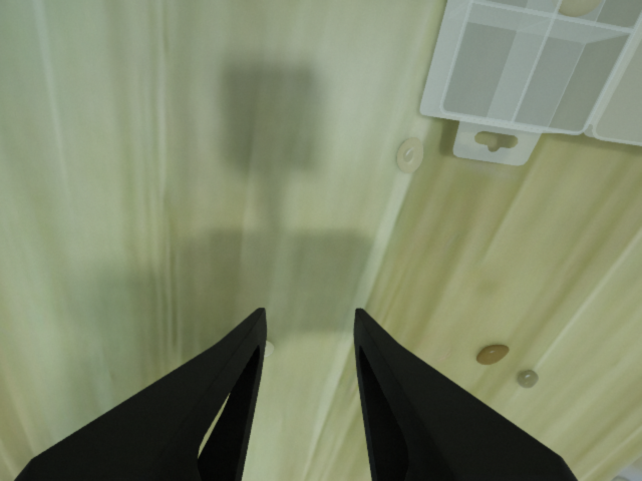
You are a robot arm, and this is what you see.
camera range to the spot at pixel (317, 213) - 14.5 cm
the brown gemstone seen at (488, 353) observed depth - 18.3 cm
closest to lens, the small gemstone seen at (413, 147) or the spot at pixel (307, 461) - the small gemstone seen at (413, 147)
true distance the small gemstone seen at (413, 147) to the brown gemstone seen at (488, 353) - 14.9 cm
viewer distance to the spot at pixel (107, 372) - 19.1 cm
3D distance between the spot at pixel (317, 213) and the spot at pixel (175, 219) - 7.6 cm
